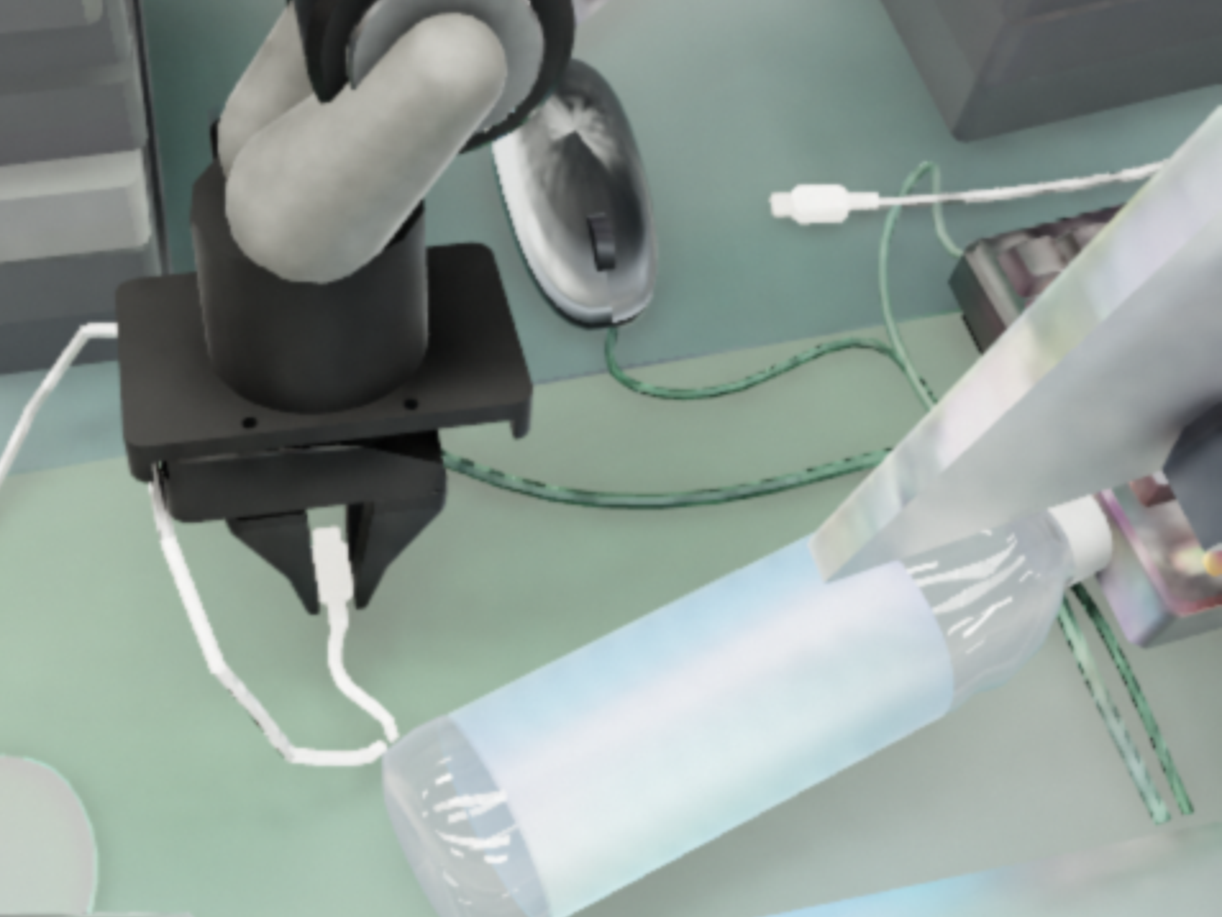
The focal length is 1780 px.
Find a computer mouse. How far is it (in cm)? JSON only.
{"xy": [580, 254], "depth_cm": 57.1}
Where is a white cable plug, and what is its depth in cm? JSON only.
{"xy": [823, 203], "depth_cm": 59.8}
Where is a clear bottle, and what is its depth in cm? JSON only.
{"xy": [608, 800], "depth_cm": 45.0}
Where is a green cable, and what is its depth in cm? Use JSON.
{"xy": [646, 503], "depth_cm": 54.8}
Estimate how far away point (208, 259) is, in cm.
42.1
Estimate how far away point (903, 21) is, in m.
0.635
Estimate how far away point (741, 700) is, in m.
0.460
